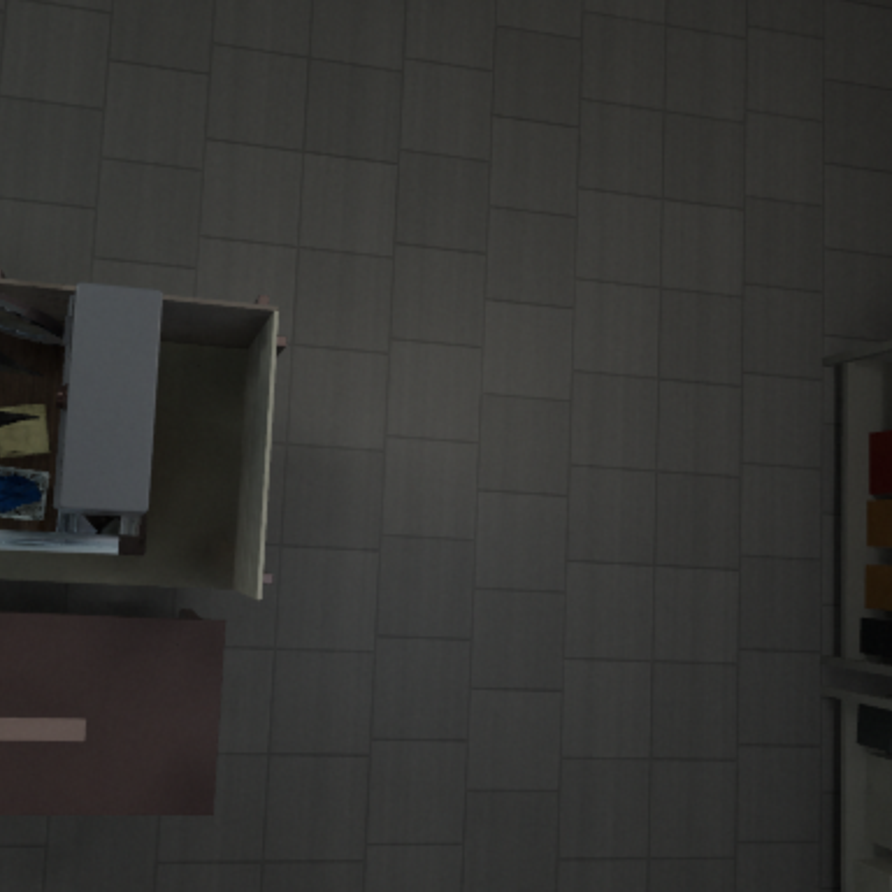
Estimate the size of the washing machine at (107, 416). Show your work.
True span ≈ 38.3 cm
Opposite edges: (100, 515), (117, 285)
Span in the image = √((117 − 100)² + (515 − 285)²) = 231 px
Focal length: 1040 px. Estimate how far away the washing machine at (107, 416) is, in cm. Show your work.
Distance = focal length × true span ÷ span in the image = 1040 × 38.3 ÷ 231 = 172.4 cm
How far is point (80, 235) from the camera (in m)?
3.075
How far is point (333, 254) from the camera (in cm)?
323.2
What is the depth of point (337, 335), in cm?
321.2
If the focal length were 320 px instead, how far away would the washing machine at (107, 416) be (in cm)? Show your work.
Distance = focal length × true span ÷ span in the image = 320 × 38.3 ÷ 231 = 53.1 cm
